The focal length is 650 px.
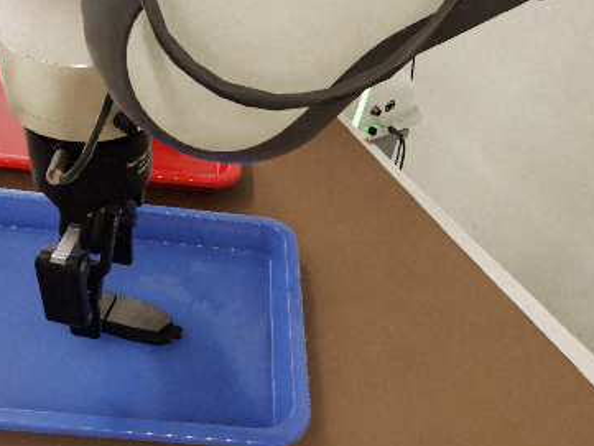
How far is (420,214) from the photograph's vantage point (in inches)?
29.61

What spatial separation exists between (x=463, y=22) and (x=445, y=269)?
0.482m

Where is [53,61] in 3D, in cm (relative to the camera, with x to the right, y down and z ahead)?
(-11.9, -7.8, 31.5)

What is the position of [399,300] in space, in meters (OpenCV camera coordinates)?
(0.099, 0.076, 0.636)

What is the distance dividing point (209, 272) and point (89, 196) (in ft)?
0.812

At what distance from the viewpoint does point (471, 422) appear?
20.98 inches

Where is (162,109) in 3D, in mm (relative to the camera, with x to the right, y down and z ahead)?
(-48, -40, 229)

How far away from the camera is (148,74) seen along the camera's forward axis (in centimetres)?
22.1

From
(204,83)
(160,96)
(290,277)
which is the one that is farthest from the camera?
(290,277)

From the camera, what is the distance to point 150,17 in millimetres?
190

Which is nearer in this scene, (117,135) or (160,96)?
(160,96)

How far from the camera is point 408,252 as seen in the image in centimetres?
69.6

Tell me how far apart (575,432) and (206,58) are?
0.477m

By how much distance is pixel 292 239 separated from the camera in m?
0.630

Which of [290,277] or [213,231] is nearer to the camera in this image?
[290,277]

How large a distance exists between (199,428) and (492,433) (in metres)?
0.243

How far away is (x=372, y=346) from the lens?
1.906 feet

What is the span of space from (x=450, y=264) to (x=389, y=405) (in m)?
0.209

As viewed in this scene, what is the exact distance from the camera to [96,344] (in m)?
0.522

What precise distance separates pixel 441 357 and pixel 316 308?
121mm

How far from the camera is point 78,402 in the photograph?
0.476m

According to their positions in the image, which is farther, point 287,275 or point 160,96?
point 287,275

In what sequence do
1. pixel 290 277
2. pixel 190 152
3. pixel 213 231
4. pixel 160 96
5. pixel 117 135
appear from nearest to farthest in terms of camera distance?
pixel 160 96 → pixel 190 152 → pixel 117 135 → pixel 290 277 → pixel 213 231
